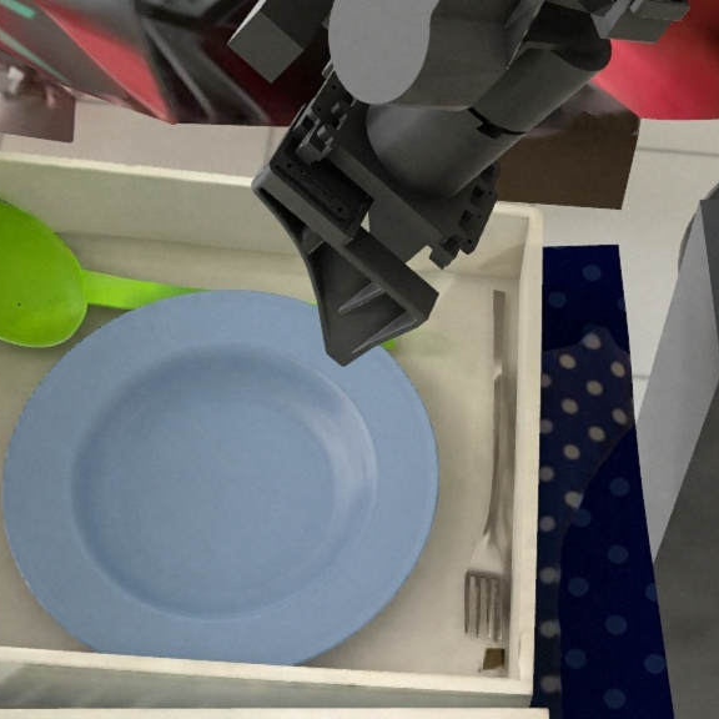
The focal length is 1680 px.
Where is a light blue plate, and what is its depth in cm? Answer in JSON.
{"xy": [209, 548], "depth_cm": 102.2}
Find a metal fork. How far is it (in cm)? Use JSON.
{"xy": [482, 561], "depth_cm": 102.7}
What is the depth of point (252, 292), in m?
1.079
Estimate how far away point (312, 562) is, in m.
1.017
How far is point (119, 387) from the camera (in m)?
1.049
